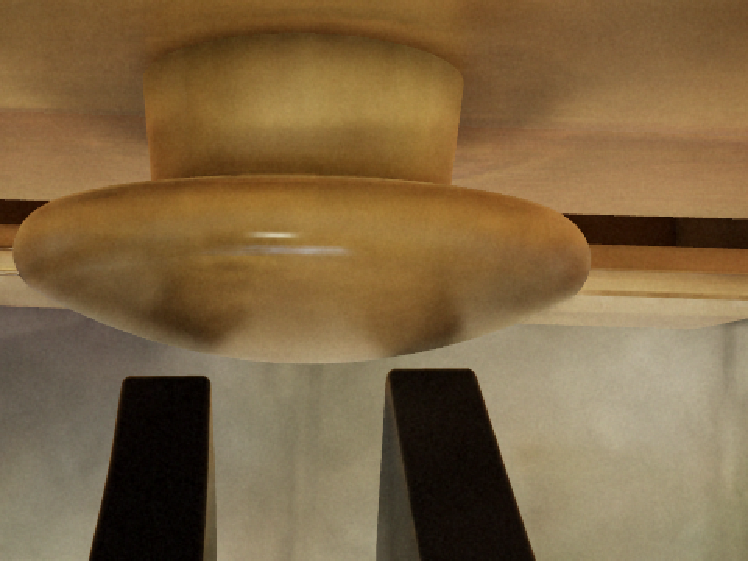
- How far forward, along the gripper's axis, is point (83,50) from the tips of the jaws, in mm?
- About 6 mm along the axis.
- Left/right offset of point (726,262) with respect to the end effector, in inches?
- Roughly 7.3 in to the right.
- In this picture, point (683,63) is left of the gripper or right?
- Pretty sure it's right.
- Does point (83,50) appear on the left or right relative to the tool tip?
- Left for point (83,50).
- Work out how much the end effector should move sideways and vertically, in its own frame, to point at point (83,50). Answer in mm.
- Aligning the claw with point (83,50) in the gripper frame takes 17 mm to the left and 35 mm up.
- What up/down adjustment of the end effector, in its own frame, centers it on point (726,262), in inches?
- The gripper's vertical error to point (726,262), expressed in its own frame, is 5.1 in down.
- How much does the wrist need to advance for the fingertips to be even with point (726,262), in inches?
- Around 12.6 in forward.
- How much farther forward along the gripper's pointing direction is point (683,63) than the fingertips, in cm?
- 0.5 cm along the approach axis.
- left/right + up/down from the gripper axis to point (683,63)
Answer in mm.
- You'd move 29 mm to the right and 34 mm up.
